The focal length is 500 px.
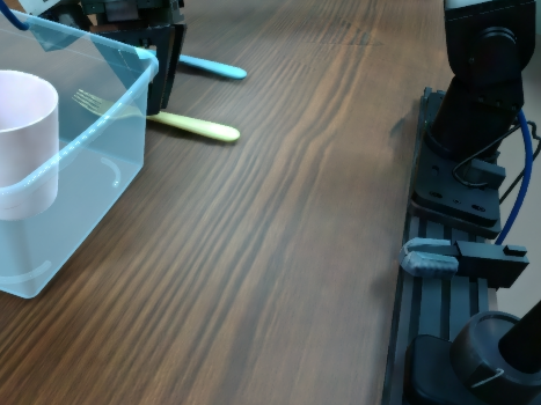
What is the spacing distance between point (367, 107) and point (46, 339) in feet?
1.38

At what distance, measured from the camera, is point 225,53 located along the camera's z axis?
2.020 ft

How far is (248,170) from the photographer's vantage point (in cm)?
44.8

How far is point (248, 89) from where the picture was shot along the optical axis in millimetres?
558

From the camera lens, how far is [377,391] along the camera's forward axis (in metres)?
0.30

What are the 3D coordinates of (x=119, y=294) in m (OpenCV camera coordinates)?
(-0.100, 0.061, 0.324)

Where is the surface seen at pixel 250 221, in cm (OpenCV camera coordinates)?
(-1.6, 1.6, 39.8)

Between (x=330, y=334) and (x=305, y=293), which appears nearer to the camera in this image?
(x=330, y=334)

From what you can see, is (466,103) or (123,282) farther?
(466,103)

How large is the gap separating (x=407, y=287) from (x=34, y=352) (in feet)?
0.81

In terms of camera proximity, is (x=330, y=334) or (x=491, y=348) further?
(x=330, y=334)

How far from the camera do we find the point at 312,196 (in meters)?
0.44

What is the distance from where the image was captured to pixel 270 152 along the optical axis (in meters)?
0.47

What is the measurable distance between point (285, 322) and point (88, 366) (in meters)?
0.13

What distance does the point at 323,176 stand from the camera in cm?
46.0

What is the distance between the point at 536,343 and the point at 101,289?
25.9 centimetres

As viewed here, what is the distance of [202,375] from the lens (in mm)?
290
